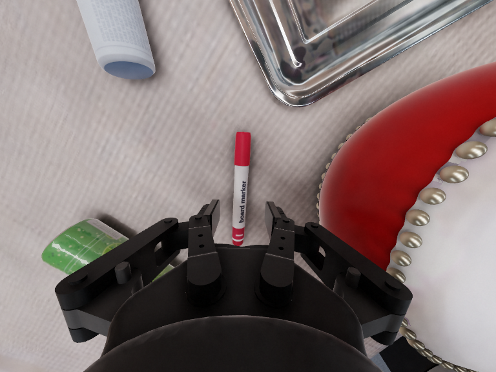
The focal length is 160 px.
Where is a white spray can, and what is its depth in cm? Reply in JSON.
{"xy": [117, 30], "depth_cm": 12.1}
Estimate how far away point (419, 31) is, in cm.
14.8
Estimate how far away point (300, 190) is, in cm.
20.4
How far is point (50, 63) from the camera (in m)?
0.161
